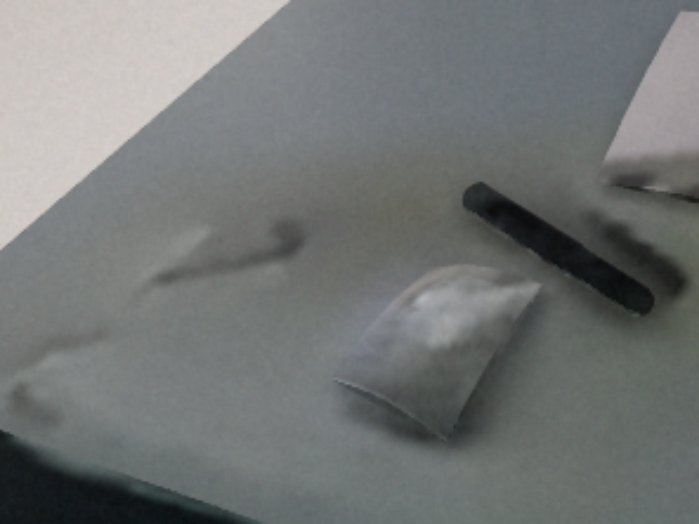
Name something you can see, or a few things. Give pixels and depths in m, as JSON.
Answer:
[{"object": "black rod", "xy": [551, 251], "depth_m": 0.418}, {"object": "curved sheet", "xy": [468, 329], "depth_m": 0.390}]

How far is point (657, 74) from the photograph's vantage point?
19.72 inches

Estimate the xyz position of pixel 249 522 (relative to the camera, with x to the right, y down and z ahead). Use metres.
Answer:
(-0.027, 0.070, 0.343)

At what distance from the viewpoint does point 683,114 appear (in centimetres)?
47.0

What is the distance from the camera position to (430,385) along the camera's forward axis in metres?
0.378

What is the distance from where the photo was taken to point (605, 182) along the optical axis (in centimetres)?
45.6

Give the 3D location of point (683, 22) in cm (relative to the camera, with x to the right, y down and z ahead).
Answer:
(14.1, -10.2, 53.6)

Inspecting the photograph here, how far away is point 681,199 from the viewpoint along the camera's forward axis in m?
0.445

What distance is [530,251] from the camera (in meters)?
0.428

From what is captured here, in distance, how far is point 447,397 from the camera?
37.6 centimetres

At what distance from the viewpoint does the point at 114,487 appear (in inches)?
14.20
